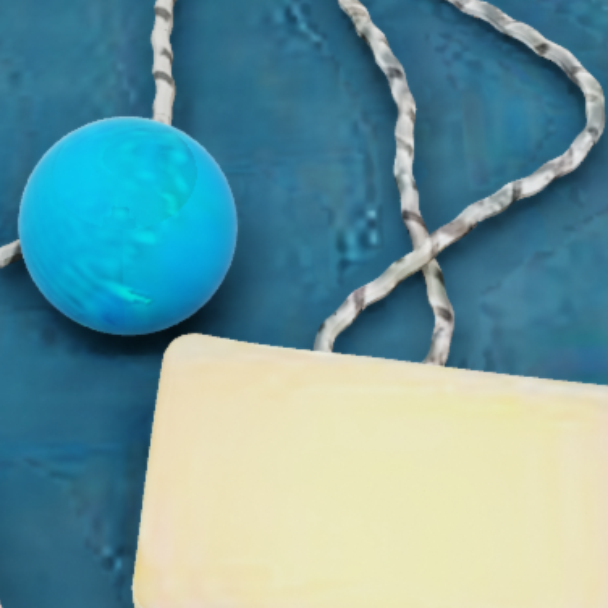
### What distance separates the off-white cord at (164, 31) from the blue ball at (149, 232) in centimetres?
9.5 centimetres

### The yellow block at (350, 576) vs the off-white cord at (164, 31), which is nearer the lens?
The yellow block

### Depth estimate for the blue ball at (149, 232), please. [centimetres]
47.8 centimetres

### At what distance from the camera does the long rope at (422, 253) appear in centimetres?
51.8 centimetres

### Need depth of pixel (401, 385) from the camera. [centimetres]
46.8 centimetres

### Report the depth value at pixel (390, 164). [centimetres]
54.5 centimetres

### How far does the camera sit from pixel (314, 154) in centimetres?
54.6 centimetres

